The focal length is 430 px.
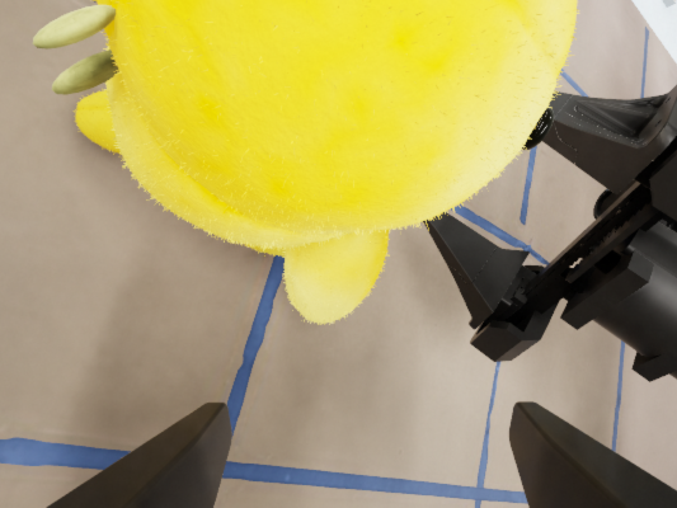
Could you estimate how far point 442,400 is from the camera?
36.2cm

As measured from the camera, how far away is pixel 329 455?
30.2 cm

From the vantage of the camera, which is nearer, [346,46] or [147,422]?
[346,46]

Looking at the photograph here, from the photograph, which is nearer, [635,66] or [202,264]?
[202,264]

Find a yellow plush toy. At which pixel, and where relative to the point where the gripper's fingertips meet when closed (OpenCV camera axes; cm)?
[423,126], offset (1.0, -5.8, -0.7)

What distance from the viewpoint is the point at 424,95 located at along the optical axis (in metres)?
0.078

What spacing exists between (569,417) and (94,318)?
470 mm

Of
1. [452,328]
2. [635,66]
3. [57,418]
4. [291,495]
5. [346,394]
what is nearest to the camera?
[57,418]

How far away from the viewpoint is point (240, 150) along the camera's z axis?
89mm

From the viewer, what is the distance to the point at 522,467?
0.264 ft

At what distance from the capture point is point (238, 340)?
0.901 feet

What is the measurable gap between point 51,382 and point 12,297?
4.6 centimetres

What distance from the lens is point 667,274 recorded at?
179mm

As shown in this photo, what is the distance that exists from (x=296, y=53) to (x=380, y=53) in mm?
14

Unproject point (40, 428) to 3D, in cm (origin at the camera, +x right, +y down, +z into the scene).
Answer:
(-14.6, 8.6, 22.0)

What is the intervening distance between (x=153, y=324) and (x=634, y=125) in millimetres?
260

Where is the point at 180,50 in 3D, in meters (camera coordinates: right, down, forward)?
(-0.028, -0.036, 0.078)

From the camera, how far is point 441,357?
0.365 m
